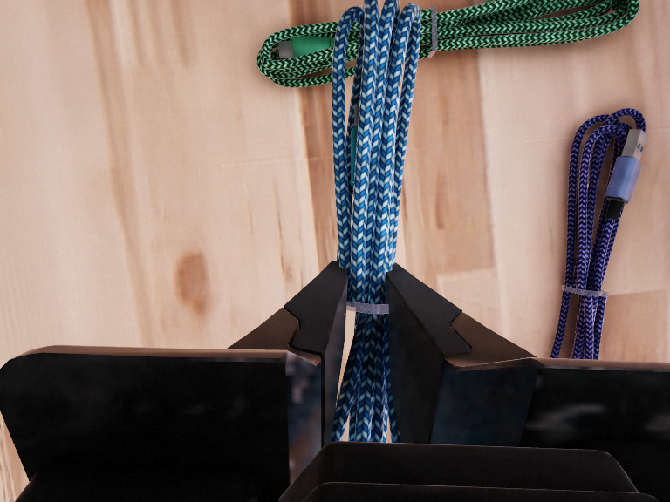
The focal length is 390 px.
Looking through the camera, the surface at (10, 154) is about 19.7 cm away.
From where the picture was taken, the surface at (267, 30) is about 18.9 cm away.
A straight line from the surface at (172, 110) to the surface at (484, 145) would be 15.5 cm long.
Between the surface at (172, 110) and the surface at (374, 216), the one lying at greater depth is the surface at (172, 110).
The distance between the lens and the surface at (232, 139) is 19.3 cm.
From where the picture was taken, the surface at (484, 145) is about 18.9 cm away.
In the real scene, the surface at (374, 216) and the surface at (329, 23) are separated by 11.6 cm, point to point.
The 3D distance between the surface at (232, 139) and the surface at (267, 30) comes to 5.4 cm.
